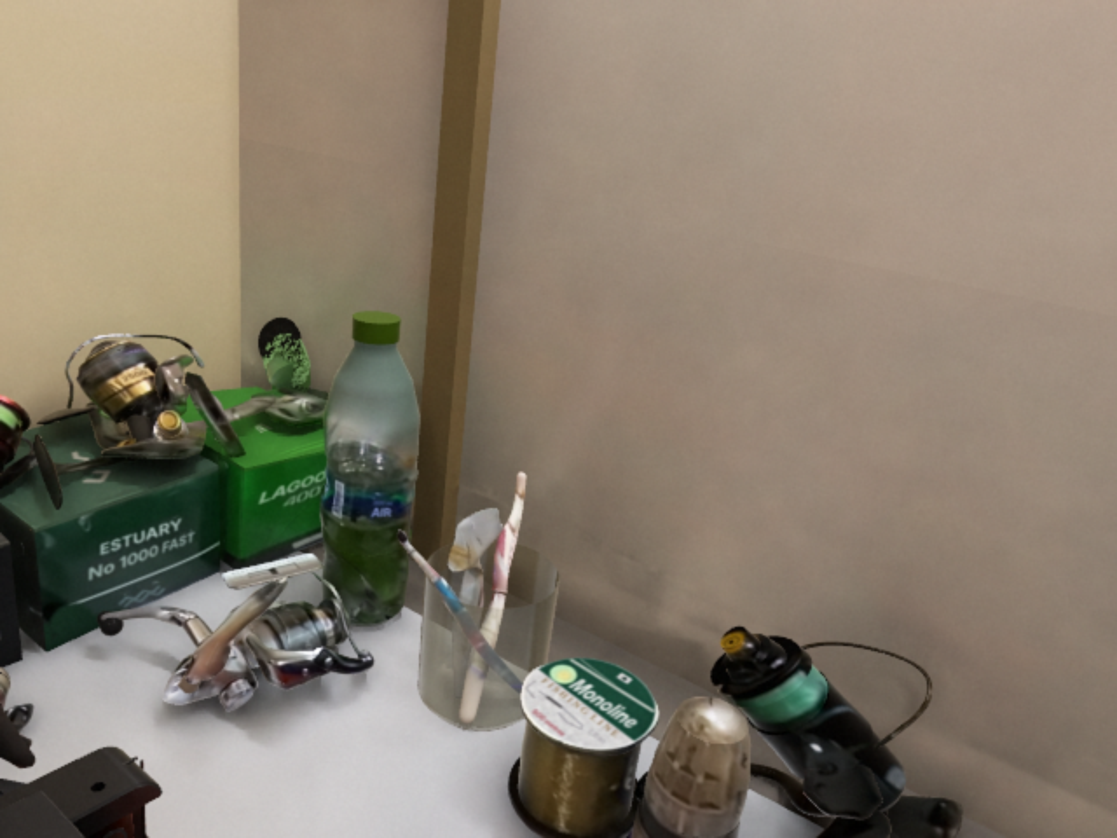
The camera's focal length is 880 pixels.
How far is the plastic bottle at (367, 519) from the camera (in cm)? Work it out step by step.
Physical span ≈ 20.0 cm
Endpoints: (363, 626), (374, 344)
Span in the image = √((374 - 363)² + (626 - 344)²) = 282 px
Distance = focal length · physical span / span in the image = 880 · 20.0 / 282 = 62.4 cm
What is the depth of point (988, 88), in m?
0.434
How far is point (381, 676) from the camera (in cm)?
57.7
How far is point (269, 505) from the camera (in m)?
0.665
